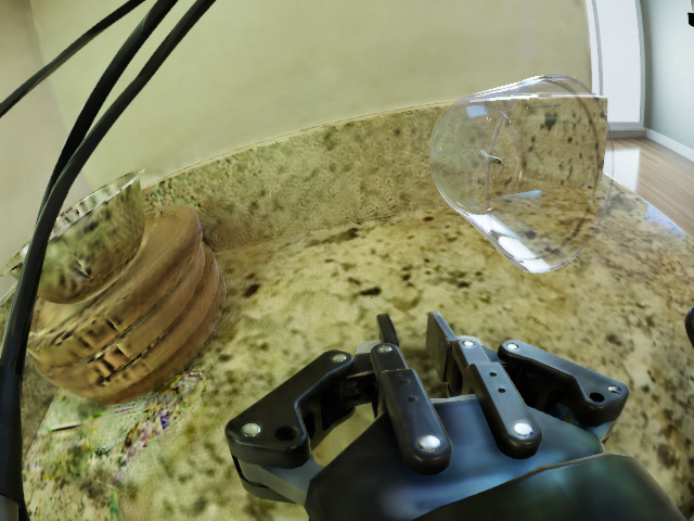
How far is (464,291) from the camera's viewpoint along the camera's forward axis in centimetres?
20.5

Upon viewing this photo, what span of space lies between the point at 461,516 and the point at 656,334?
201 millimetres

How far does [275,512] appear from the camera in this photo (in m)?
0.112

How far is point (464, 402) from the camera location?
0.286 feet

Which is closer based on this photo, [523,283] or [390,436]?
[390,436]

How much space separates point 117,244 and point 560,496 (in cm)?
22.1

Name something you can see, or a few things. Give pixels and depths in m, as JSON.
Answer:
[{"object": "clear food processor bowl", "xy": [558, 154], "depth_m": 0.221}, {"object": "wooden plate", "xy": [180, 337], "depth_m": 0.189}]

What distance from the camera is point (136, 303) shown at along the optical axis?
15.6 cm

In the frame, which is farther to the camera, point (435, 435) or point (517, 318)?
point (517, 318)

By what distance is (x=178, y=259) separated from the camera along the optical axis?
0.185m

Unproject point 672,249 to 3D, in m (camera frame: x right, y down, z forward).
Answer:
(0.284, -0.010, 0.167)

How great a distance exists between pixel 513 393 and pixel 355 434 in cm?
9.1

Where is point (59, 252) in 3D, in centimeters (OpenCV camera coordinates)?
(-16.1, -0.5, 12.3)

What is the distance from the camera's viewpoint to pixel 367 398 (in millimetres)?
116

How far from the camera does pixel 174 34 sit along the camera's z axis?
53 mm

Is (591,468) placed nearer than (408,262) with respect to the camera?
Yes

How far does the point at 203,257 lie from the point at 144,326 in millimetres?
83

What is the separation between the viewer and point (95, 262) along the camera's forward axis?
0.147 metres
